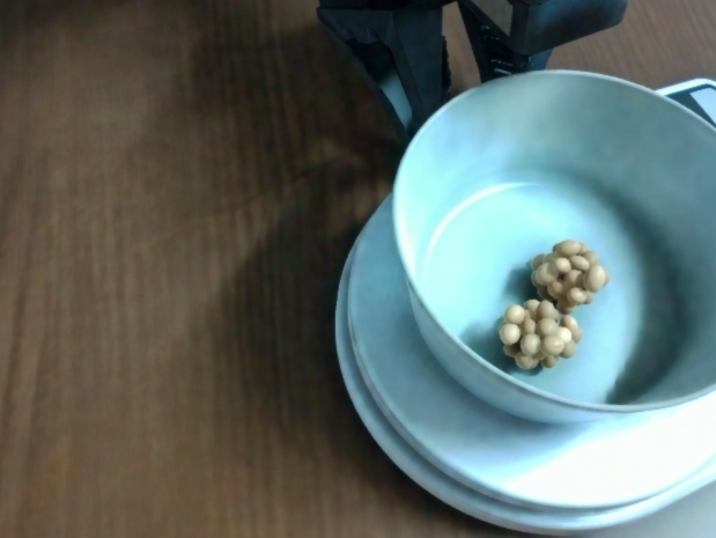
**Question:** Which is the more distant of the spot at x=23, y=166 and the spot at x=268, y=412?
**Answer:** The spot at x=23, y=166

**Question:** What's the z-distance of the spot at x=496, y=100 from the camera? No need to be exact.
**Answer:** ~26 cm

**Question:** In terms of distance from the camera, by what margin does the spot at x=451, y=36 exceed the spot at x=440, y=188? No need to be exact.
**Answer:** ~11 cm

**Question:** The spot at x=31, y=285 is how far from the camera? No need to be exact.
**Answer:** ~31 cm

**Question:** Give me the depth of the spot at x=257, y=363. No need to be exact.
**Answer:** ~30 cm

